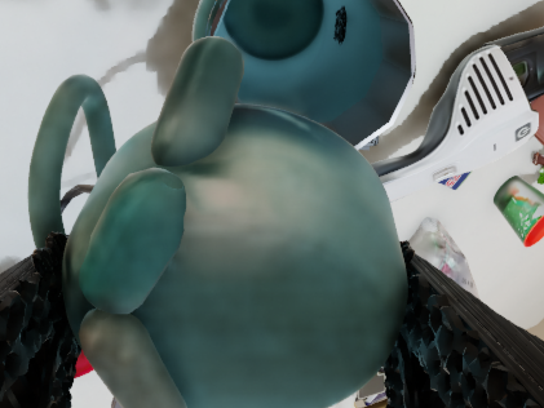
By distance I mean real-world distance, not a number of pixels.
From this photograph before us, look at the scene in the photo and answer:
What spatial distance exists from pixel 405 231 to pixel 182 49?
0.453 metres

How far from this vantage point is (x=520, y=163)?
72.8cm

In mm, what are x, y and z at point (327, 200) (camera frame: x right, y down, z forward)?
(8, 0, 71)

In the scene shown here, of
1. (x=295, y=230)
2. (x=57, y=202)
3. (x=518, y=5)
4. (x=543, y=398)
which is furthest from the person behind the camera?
(x=518, y=5)

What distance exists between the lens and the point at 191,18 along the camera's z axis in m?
0.334

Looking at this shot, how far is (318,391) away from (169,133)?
0.055m

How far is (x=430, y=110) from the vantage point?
20.84 inches

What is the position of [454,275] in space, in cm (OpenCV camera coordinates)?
(25.3, 10.2, 65.4)

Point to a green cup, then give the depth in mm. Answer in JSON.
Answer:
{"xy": [517, 200], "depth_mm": 714}

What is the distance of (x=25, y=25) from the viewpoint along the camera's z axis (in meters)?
0.281

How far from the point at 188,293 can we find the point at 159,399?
0.025 m

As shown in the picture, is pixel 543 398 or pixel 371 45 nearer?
pixel 543 398

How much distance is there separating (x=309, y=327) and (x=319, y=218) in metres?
0.019

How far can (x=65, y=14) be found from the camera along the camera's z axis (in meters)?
0.290

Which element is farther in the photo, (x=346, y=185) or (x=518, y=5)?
(x=518, y=5)

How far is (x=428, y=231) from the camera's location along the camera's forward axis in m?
0.675

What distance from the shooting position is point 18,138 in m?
0.335

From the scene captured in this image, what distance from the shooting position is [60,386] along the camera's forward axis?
0.267ft
